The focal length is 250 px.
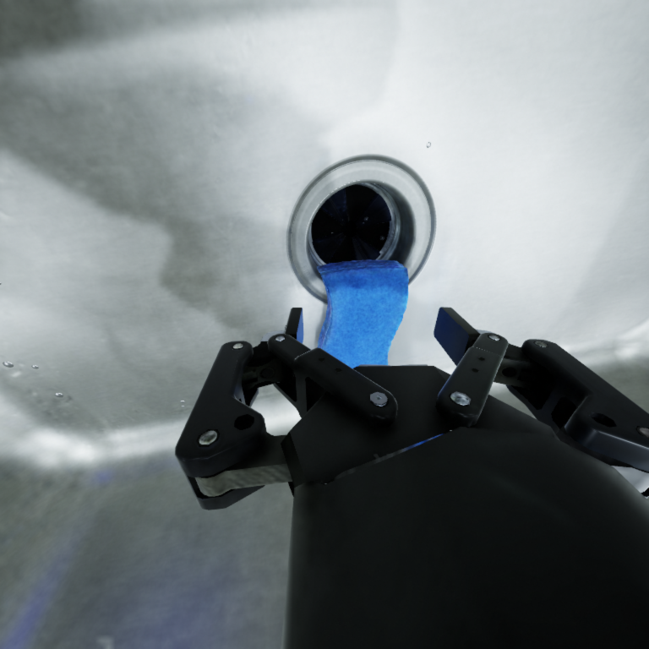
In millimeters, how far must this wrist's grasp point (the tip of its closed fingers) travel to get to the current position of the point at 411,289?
78

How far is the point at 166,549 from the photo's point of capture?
213 millimetres

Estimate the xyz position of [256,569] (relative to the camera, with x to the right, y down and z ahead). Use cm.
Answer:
(-5.4, 19.5, 19.6)

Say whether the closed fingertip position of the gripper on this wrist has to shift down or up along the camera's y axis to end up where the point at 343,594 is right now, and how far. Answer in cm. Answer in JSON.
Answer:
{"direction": "down", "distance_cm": 4.6}

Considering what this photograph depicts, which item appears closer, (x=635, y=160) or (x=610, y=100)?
(x=610, y=100)

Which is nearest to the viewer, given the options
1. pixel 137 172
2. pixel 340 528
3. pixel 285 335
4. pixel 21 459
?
pixel 340 528

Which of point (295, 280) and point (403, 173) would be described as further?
point (295, 280)

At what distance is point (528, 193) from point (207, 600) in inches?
15.48

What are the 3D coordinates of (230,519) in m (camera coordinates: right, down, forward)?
(-0.086, 0.178, 0.224)

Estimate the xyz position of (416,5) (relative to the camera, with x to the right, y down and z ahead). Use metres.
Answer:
(0.046, -0.160, 0.123)

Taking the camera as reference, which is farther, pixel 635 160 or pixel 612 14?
pixel 635 160

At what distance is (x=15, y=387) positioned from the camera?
22.3cm

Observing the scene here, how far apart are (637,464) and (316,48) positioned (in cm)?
21.3

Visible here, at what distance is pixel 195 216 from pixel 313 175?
0.085 m

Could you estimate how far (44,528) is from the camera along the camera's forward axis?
0.228 metres

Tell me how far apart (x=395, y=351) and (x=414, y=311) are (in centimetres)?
4.9

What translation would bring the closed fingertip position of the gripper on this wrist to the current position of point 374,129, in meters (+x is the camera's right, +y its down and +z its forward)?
(0.003, -0.114, -0.018)

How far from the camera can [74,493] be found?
0.252 metres

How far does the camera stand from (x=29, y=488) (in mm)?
238

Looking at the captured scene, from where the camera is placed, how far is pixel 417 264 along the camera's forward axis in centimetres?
21.6

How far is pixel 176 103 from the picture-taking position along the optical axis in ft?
0.440

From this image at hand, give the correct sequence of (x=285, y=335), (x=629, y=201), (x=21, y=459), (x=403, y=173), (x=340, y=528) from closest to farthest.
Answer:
(x=340, y=528) → (x=285, y=335) → (x=403, y=173) → (x=629, y=201) → (x=21, y=459)

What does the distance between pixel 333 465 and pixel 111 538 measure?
0.985 feet

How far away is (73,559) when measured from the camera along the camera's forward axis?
8.54 inches

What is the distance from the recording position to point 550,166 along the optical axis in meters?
0.177

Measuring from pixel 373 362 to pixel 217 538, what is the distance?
0.677 feet

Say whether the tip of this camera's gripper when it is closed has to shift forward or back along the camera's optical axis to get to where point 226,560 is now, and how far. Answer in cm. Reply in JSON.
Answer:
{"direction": "forward", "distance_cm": 2.9}
